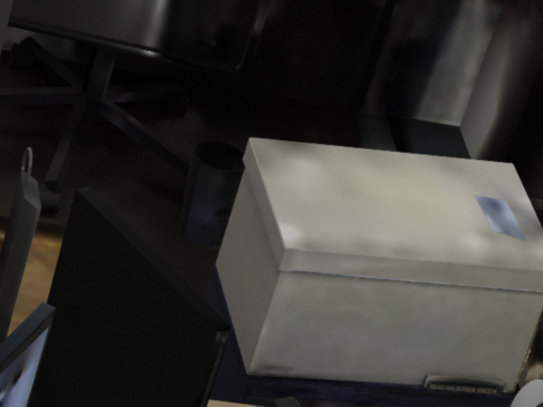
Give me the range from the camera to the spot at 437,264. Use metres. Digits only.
4.52
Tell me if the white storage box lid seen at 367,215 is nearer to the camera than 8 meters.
yes
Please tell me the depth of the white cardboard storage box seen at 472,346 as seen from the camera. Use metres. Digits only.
4.64
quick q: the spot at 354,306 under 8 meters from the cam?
yes
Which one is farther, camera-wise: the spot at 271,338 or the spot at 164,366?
spot at 271,338
